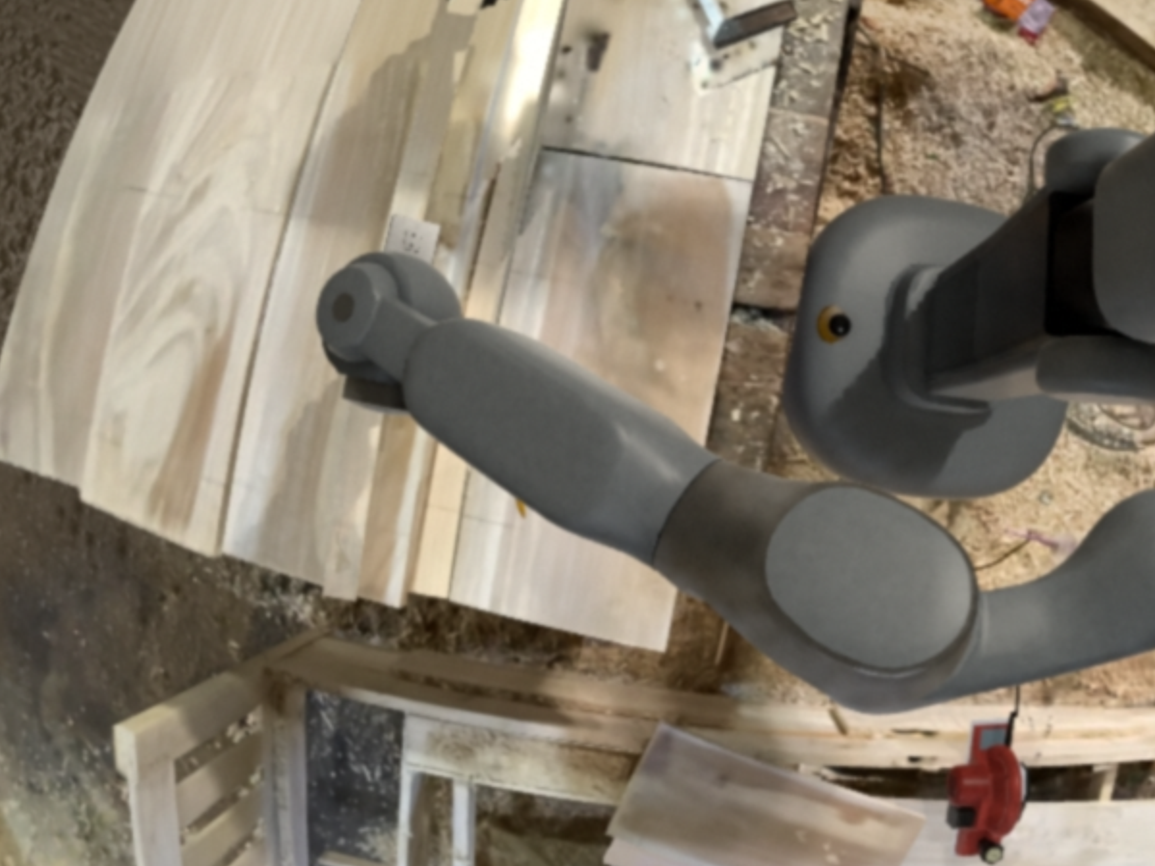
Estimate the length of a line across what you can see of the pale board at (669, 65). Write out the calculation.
Actual span ≈ 25.2 cm
Endpoints: (559, 45), (773, 85)
Span in pixels = √((773 − 559)² + (85 − 45)²) = 218 px
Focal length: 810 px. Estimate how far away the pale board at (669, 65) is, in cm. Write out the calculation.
Distance from the camera = focal length × actual span ÷ span in pixels = 810 × 25.2 ÷ 218 = 93.6 cm
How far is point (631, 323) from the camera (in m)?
0.86
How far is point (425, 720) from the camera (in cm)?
128.7
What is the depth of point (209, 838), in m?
1.04
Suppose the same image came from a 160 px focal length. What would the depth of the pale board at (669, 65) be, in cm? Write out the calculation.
Distance from the camera = focal length × actual span ÷ span in pixels = 160 × 25.2 ÷ 218 = 18.5 cm
